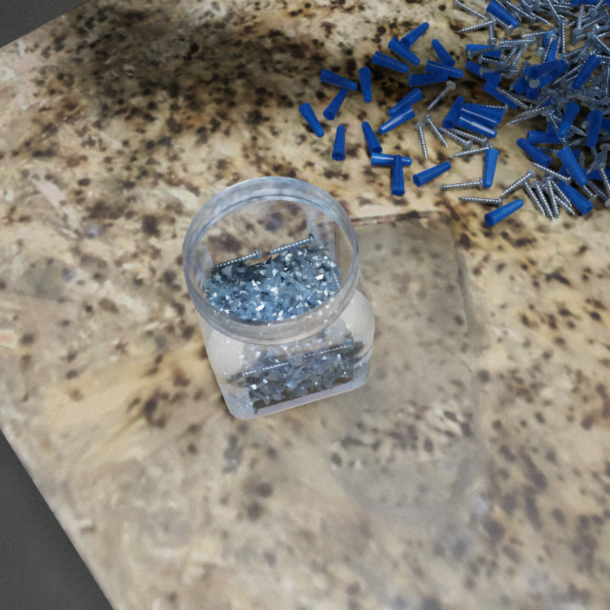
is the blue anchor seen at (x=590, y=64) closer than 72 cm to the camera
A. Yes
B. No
A. Yes
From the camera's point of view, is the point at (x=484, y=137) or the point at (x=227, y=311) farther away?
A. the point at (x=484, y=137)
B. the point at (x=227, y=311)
A. the point at (x=484, y=137)
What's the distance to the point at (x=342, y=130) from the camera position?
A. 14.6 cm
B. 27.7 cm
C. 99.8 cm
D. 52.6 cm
D. 52.6 cm
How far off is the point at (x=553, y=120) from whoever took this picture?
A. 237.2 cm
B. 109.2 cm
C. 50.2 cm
C. 50.2 cm
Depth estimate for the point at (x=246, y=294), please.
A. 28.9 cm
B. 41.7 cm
B. 41.7 cm
